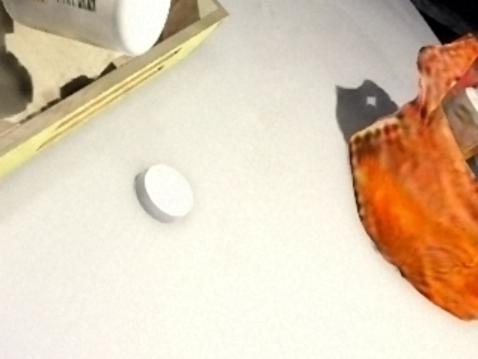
Quick one: depth of the white container? [inches] A rough figure will do. -> 14 inches
Checking: how far is the white lid from my camera right now? [inches] A rough figure will do. -> 19 inches
narrower than 3 inches, the white lid? Yes or no? -> yes
